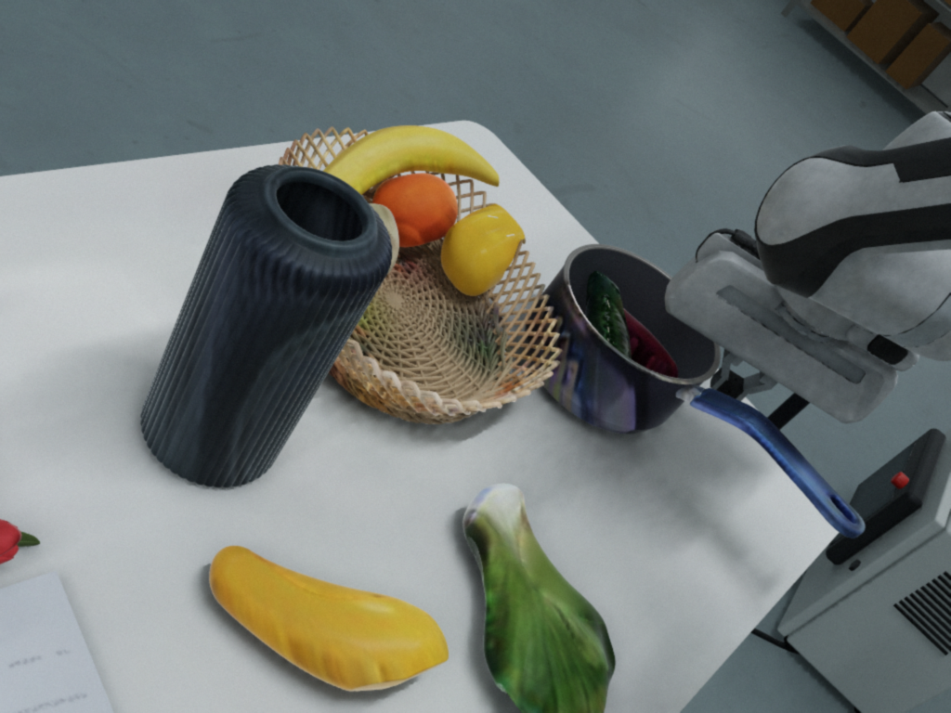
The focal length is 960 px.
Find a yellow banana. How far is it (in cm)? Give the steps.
Location: (414, 155)
Edge pixels: (330, 163), (479, 154)
Size in pixels = sqrt((479 - 330)**2 + (163 - 154)**2) = 149 px
True size ~ 13.7 cm
Distance = focal length * true size / size in pixels = 960 * 13.7 / 149 = 88.3 cm
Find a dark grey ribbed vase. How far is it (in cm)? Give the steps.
Location: (236, 396)
Edge pixels: (185, 298), (336, 358)
Size in pixels = sqrt((336 - 185)**2 + (358 - 298)**2) = 162 px
True size ~ 9.2 cm
Distance = focal length * true size / size in pixels = 960 * 9.2 / 162 = 54.5 cm
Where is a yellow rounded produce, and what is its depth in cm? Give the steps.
Location: (475, 254)
Edge pixels: (449, 280), (512, 217)
Size in pixels = sqrt((512 - 449)**2 + (280 - 217)**2) = 89 px
True size ~ 8.1 cm
Distance = focal length * true size / size in pixels = 960 * 8.1 / 89 = 87.4 cm
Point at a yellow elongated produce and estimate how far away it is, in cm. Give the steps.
Location: (375, 645)
Edge pixels: (211, 591), (438, 666)
Size in pixels = sqrt((438 - 211)**2 + (666 - 591)**2) = 239 px
True size ~ 13.7 cm
Distance = focal length * true size / size in pixels = 960 * 13.7 / 239 = 55.0 cm
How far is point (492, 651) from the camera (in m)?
0.603
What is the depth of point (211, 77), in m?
2.252
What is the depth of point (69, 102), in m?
1.955
